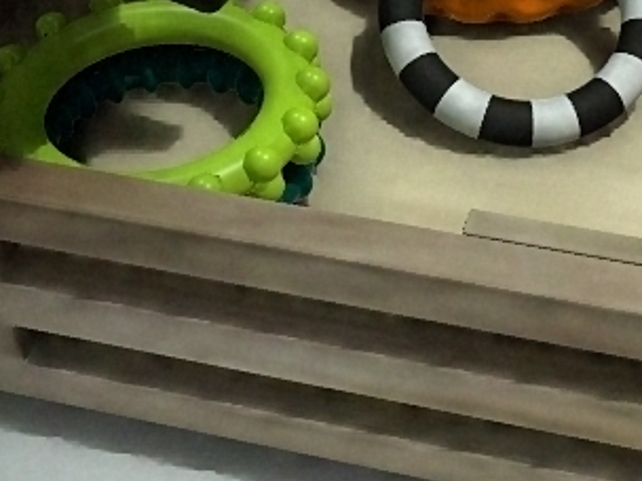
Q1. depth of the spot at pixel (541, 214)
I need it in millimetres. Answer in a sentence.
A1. The depth is 267 millimeters.

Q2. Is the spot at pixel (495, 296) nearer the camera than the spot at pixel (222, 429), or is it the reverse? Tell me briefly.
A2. The spot at pixel (495, 296), I think.

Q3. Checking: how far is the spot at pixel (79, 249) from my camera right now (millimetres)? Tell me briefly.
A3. Approximately 212 millimeters.

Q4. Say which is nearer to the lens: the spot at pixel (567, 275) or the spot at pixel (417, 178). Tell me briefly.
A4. Closer: the spot at pixel (567, 275)

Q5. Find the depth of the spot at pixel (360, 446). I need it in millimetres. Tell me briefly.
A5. Close to 226 millimeters.

